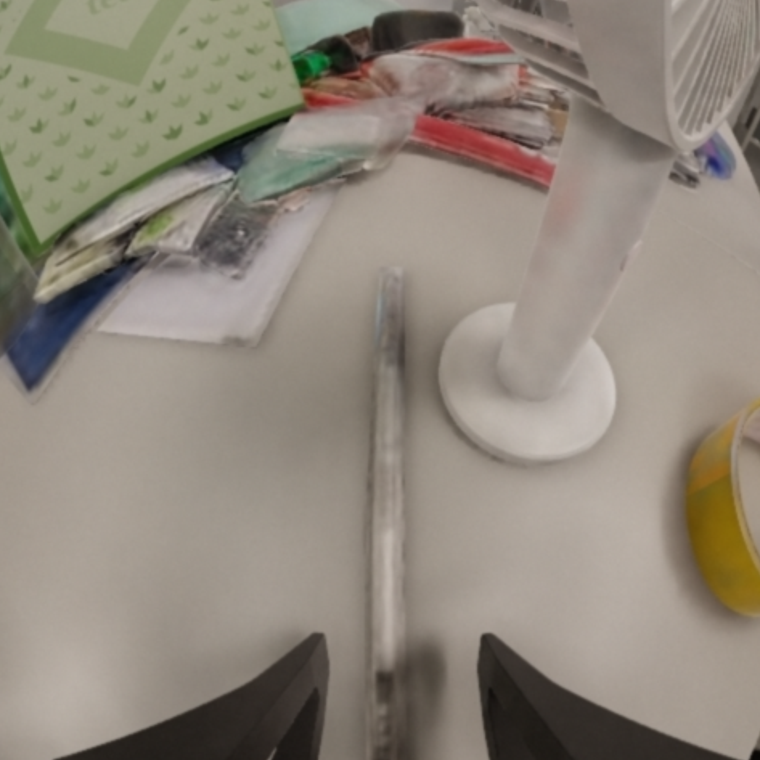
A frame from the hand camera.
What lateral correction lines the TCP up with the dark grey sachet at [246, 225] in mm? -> 86 mm left.
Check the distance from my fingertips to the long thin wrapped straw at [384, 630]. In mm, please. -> 17 mm.
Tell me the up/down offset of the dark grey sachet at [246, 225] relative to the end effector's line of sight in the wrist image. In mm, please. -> 144 mm up.
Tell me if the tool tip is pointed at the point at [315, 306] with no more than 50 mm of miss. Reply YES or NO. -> NO.
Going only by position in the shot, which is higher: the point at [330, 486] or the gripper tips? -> The point at [330, 486].
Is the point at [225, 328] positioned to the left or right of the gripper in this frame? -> Left.
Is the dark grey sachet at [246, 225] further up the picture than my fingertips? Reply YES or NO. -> YES.
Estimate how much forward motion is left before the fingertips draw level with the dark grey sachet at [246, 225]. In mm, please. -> 125 mm.
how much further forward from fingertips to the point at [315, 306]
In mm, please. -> 98 mm.
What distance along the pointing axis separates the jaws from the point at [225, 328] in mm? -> 88 mm.
